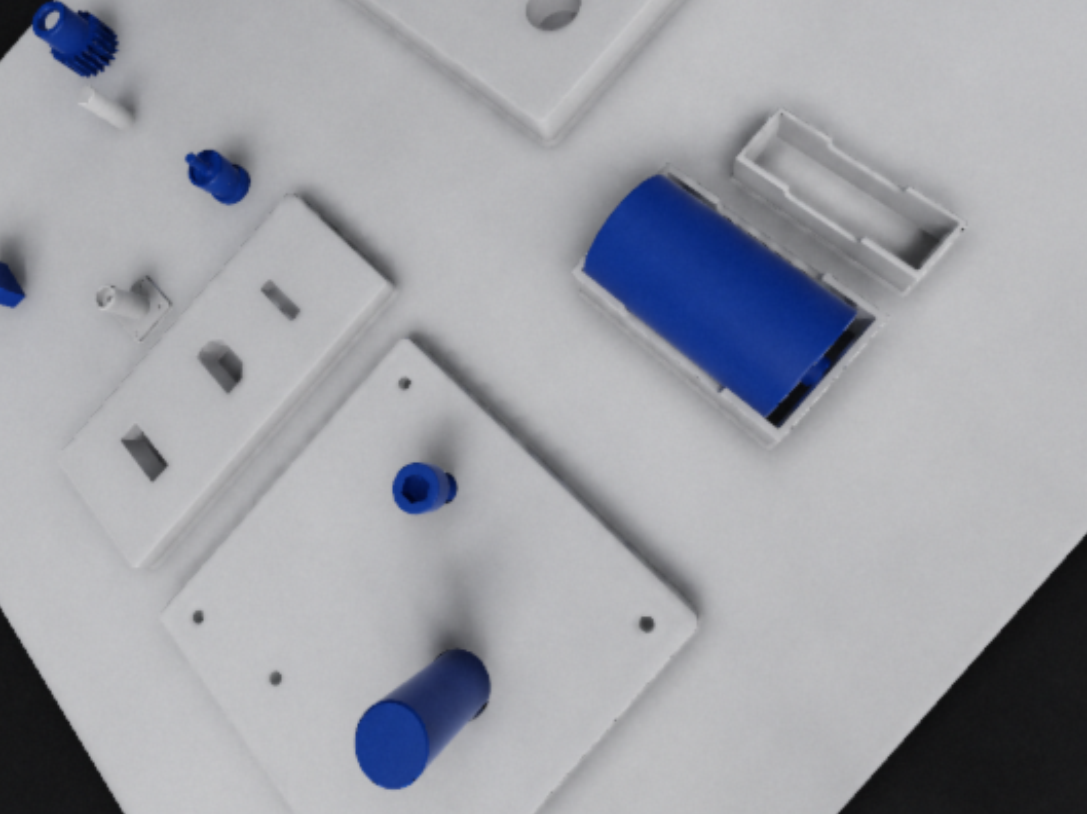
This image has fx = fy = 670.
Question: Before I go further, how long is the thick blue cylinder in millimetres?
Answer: 61 mm

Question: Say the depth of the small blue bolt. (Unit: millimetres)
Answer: 165 mm

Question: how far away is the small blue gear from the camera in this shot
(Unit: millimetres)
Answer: 252 mm

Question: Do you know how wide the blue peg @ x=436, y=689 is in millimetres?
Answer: 17 mm

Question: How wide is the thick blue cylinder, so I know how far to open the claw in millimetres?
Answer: 32 mm

